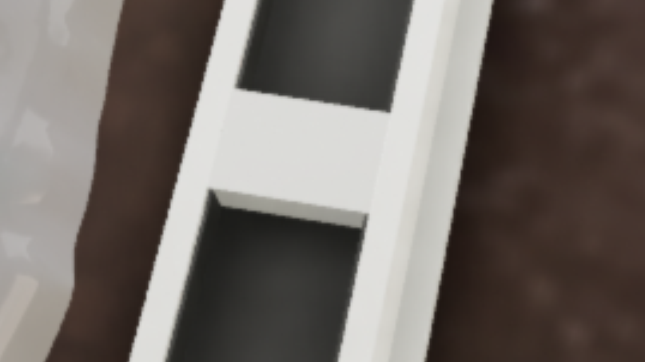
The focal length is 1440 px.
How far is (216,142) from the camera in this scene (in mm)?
134

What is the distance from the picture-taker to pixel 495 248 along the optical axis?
145mm

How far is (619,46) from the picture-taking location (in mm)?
152

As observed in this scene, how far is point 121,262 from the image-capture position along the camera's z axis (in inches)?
5.86

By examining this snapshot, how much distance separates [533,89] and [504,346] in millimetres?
28

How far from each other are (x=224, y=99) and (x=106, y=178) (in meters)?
0.023

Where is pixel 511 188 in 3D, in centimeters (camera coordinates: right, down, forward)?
(2.0, 0.1, 14.8)

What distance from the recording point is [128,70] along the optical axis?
0.157m

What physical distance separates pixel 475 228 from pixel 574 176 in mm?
12

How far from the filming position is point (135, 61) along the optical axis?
15.7cm

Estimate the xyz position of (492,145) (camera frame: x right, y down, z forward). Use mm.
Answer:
(18, -4, 150)

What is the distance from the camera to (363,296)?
0.127 metres

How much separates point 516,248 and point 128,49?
47mm

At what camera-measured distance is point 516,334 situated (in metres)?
0.142

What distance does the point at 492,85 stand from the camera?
0.499 ft

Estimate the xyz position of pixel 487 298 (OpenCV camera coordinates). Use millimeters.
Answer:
(17, 12, 144)
